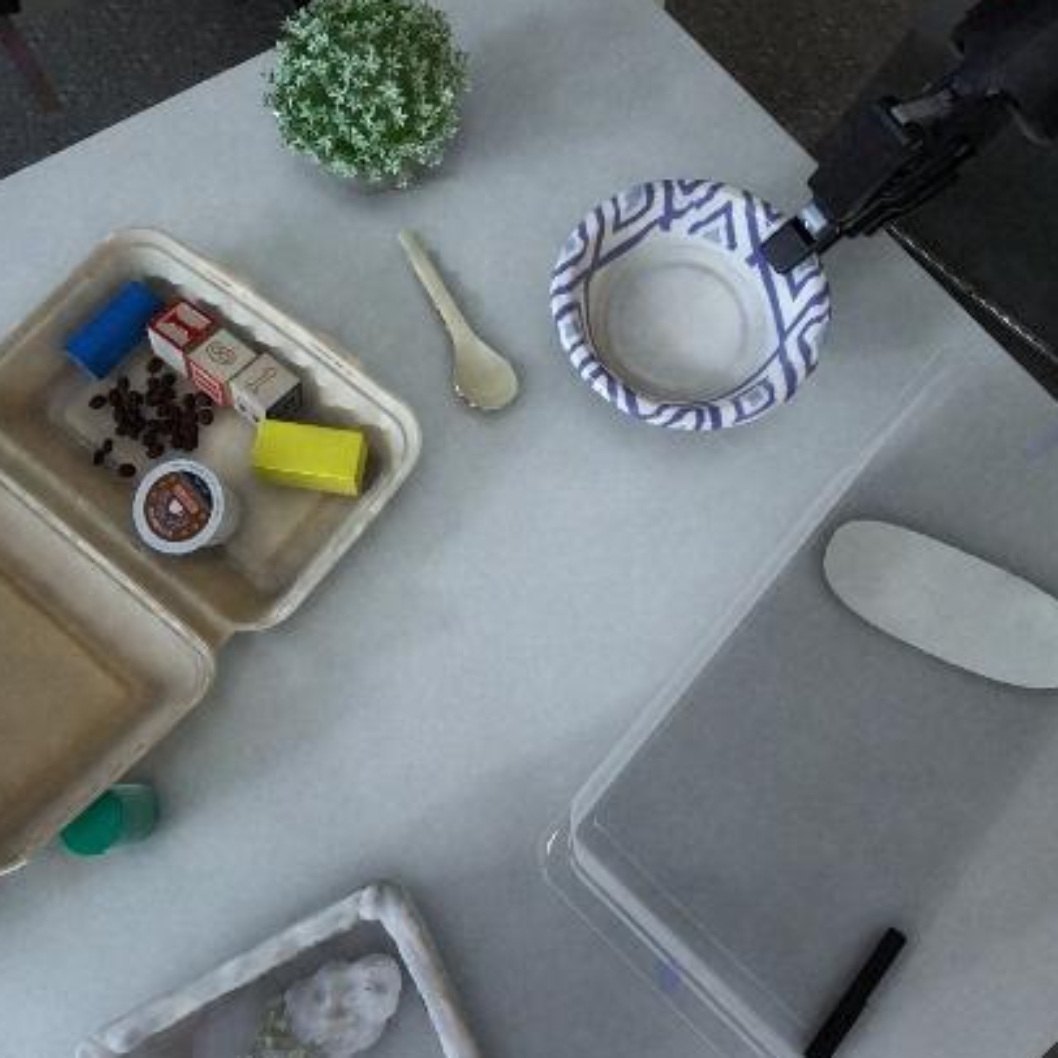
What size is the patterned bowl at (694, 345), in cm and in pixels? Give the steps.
Actual span ≈ 15.0 cm
Opposite edges: (552, 304), (831, 304)
Apparent span = 831 - 552 = 279 px
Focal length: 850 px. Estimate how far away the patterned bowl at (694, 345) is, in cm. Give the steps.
Depth = focal length * actual span / apparent span = 850 * 15.0 / 279 = 45.7 cm
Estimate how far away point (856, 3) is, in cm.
164.1
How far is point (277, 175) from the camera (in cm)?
59.3
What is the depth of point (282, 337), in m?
0.50
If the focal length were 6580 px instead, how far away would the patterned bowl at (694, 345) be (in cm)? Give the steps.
Depth = focal length * actual span / apparent span = 6580 * 15.0 / 279 = 353.8 cm
